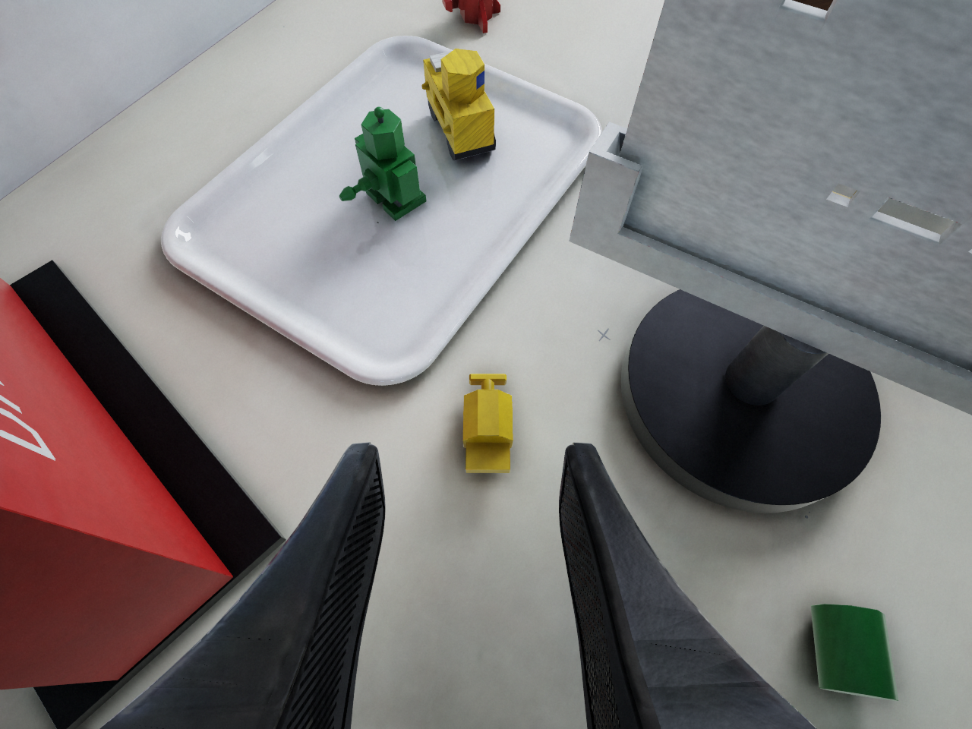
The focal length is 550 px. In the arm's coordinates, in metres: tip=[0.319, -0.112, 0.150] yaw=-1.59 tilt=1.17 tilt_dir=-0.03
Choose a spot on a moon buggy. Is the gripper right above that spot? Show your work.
Moon buggy: at (462, 124)
Spot straight below the gripper: (475, 562)
Offset right in the image ~ -0.009 m
Offset up in the image ~ 0.259 m
Image right, in the arm's axes = (cos(yaw), sin(yaw)) = (cos(-1.59), sin(-1.59)) = (-0.019, -1.000)
Image up, in the arm's axes = (-sin(yaw), cos(yaw)) = (1.000, -0.019)
Move = offset right * image right + offset up * image up = -0.009 * (-0.019, -1.000) + 0.259 * (1.000, -0.019) = (0.259, 0.004) m
New position = tip + move = (0.319, -0.112) + (0.259, 0.004) = (0.578, -0.108) m
Distance to move = sqrt(0.259**2 + 0.004**2) = 0.259 m
Lined up (within 0.02 m)? 0.259 >= 0.02, so no
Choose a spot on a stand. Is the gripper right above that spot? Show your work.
Stand: at (703, 411)
Spot straight below the gripper: (475, 562)
Offset right in the image ~ 0.117 m
Offset up in the image ~ 0.070 m
Image right, in the arm's axes = (cos(yaw), sin(yaw)) = (cos(-1.59), sin(-1.59)) = (-0.019, -1.000)
Image up, in the arm's axes = (-sin(yaw), cos(yaw)) = (1.000, -0.019)
Move = offset right * image right + offset up * image up = 0.117 * (-0.019, -1.000) + 0.070 * (1.000, -0.019) = (0.068, -0.118) m
New position = tip + move = (0.319, -0.112) + (0.068, -0.118) = (0.387, -0.230) m
Distance to move = sqrt(0.068**2 + (-0.118)**2) = 0.136 m
Lined up (within 0.02 m)? 0.136 >= 0.02, so no
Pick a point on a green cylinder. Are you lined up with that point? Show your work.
Green cylinder: at (866, 672)
Spot straight below the gripper: (475, 562)
Offset right in the image ~ 0.159 m
Offset up in the image ~ -0.046 m
Image right, in the arm's axes = (cos(yaw), sin(yaw)) = (cos(-1.59), sin(-1.59)) = (-0.019, -1.000)
Image up, in the arm's axes = (-sin(yaw), cos(yaw)) = (1.000, -0.019)
Move = offset right * image right + offset up * image up = 0.159 * (-0.019, -1.000) + (-0.046) * (1.000, -0.019) = (-0.049, -0.158) m
New position = tip + move = (0.319, -0.112) + (-0.049, -0.158) = (0.270, -0.270) m
Distance to move = sqrt((-0.049)**2 + (-0.158)**2) = 0.165 m
Lined up (within 0.02 m)? 0.165 >= 0.02, so no
